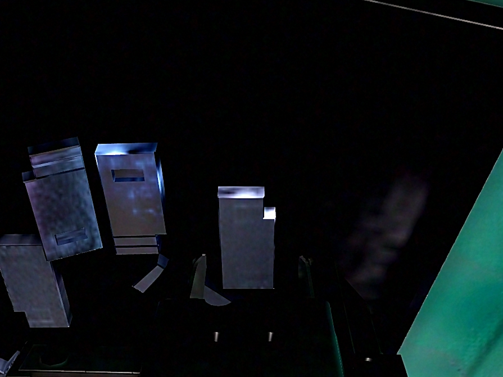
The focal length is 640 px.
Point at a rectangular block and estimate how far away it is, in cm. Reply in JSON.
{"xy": [237, 228], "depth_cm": 21.3}
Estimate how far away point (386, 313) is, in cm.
24.1
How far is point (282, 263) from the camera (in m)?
0.231
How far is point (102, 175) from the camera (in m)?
0.201
